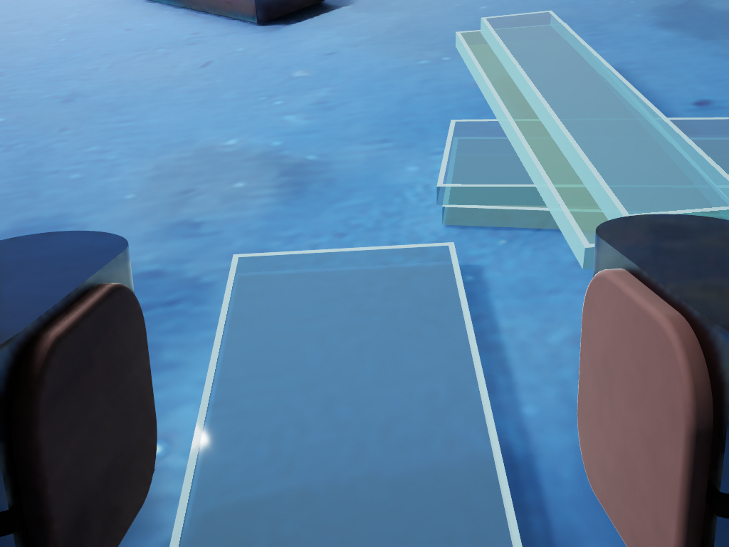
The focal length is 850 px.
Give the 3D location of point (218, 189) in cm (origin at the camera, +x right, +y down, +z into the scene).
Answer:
(-4.0, -2.3, 23.0)

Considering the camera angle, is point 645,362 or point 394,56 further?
point 394,56

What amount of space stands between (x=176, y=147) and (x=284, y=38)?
10.8 centimetres

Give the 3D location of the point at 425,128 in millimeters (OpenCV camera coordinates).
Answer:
(19, -44, 259)

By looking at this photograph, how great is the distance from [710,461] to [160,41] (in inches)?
12.29

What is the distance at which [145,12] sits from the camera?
1.270 feet

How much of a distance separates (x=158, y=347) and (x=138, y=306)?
0.067 meters

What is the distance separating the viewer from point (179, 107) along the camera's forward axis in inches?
11.16

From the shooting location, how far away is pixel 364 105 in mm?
277

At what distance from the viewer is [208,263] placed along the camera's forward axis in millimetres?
198

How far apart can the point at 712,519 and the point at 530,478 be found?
5.7 centimetres

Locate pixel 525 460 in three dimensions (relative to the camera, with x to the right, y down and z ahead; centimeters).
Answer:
(2.7, 3.1, 14.0)

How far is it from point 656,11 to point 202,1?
0.638 ft

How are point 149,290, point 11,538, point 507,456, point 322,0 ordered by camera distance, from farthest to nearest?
1. point 322,0
2. point 149,290
3. point 507,456
4. point 11,538

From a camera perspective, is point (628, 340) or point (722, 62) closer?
point (628, 340)

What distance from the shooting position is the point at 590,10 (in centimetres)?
35.7

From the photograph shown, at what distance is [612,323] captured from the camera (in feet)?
0.321

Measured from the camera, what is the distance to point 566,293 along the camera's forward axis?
181 millimetres

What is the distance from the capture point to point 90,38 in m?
0.356

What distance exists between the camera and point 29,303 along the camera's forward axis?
3.54 inches

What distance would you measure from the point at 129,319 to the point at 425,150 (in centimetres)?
15.5

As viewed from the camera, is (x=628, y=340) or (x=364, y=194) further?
(x=364, y=194)

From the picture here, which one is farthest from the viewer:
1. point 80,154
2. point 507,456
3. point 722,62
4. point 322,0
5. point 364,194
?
point 322,0
